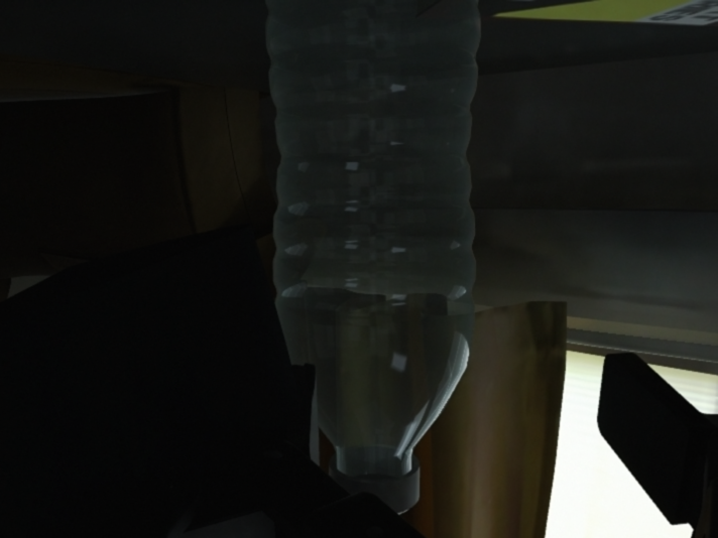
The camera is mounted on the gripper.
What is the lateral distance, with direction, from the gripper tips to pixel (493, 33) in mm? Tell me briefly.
That's 87 mm to the right.
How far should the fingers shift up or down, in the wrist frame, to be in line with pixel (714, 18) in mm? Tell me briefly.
101 mm up.
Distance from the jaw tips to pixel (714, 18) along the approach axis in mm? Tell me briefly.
Around 218 mm forward.
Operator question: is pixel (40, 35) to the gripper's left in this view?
yes
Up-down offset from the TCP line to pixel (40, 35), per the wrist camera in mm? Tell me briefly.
Nudge it 96 mm up.
